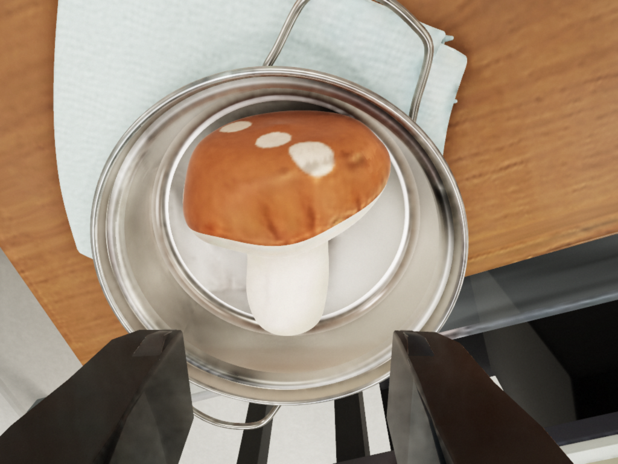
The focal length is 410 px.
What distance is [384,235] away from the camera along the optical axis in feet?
0.459

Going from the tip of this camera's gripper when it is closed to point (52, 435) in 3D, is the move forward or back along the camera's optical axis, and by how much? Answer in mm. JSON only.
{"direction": "back", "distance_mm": 32}

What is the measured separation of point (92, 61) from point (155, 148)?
37 mm

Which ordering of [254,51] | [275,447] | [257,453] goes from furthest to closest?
[275,447], [257,453], [254,51]

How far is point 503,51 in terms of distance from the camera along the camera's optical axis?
126 mm

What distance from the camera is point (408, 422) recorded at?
0.236 ft

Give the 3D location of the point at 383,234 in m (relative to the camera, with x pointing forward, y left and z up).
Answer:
(0.140, -0.025, -0.001)

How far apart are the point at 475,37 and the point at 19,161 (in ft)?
0.510

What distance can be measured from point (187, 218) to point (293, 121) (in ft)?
0.117

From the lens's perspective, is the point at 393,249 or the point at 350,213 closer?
the point at 350,213

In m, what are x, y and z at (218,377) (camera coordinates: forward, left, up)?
(0.133, 0.029, -0.047)

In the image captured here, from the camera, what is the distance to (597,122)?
13.3cm

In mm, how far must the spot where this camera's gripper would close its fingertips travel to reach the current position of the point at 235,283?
66

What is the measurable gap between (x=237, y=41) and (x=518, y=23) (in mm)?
83

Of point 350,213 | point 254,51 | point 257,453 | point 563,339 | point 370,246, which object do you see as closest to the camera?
point 350,213

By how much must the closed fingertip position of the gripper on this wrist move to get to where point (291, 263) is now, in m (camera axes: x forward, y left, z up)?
(0.027, 0.001, 0.021)

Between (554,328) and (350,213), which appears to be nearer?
(350,213)

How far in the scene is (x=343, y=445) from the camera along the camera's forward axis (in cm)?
35.5

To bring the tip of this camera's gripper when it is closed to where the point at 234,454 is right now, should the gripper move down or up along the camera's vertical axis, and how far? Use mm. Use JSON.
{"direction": "down", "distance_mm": 592}

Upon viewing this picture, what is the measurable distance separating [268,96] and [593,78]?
10.0 centimetres

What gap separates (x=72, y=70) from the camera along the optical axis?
12.3 cm

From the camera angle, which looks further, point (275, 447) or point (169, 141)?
point (275, 447)

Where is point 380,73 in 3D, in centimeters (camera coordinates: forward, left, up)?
(11.9, -2.1, 4.5)

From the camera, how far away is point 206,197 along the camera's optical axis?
0.305 feet

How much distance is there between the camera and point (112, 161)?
0.327 ft

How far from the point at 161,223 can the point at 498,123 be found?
0.115 metres

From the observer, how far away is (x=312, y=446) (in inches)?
44.84
